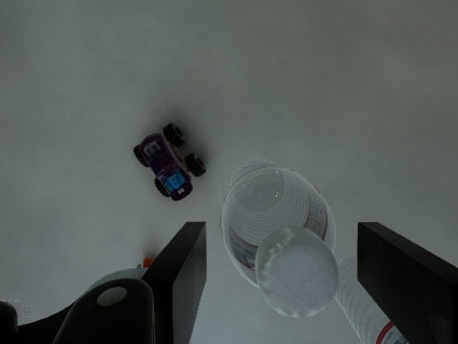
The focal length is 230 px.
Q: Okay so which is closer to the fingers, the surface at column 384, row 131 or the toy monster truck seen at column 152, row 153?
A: toy monster truck seen at column 152, row 153
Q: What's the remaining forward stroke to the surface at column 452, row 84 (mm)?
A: 189
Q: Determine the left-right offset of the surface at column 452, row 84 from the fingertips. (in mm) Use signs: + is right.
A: 234
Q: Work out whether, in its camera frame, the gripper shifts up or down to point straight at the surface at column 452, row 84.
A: up
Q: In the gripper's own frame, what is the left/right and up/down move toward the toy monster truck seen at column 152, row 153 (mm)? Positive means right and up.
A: -104, 27
